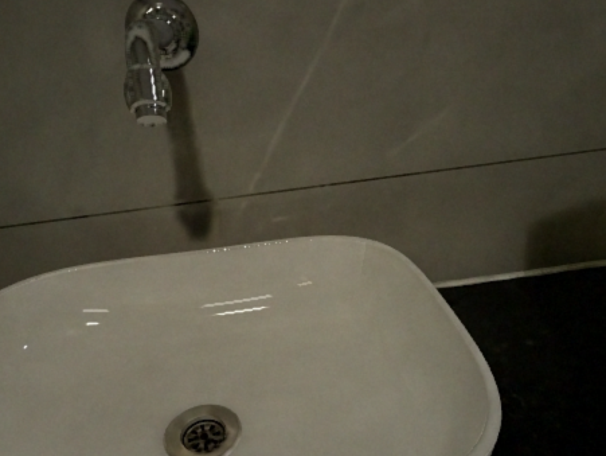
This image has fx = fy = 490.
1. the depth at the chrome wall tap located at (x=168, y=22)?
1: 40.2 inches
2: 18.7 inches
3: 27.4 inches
2
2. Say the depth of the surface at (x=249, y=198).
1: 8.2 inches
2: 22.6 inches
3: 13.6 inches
2
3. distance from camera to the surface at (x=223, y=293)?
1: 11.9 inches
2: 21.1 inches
2
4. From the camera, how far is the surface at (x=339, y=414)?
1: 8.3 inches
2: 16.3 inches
2
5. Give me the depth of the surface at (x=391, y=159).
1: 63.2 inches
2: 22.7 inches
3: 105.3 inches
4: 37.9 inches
2
